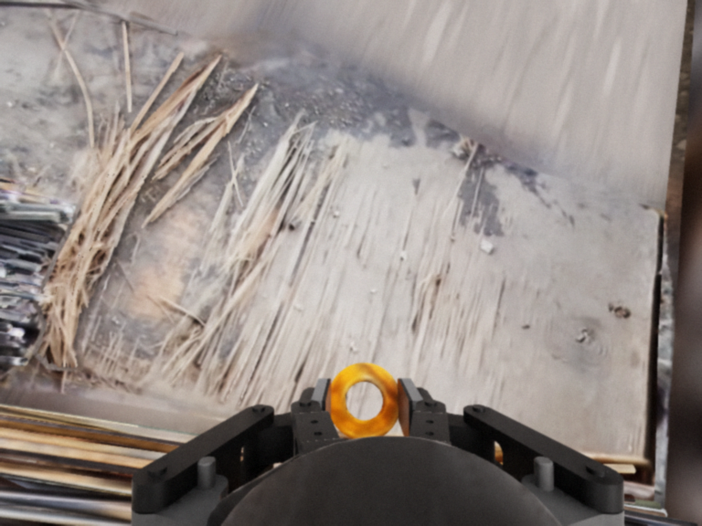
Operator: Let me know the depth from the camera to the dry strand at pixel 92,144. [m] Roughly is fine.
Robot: 0.40 metres.
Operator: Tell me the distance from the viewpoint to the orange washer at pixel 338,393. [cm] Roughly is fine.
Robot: 19 centimetres.
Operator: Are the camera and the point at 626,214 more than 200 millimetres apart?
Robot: Yes.
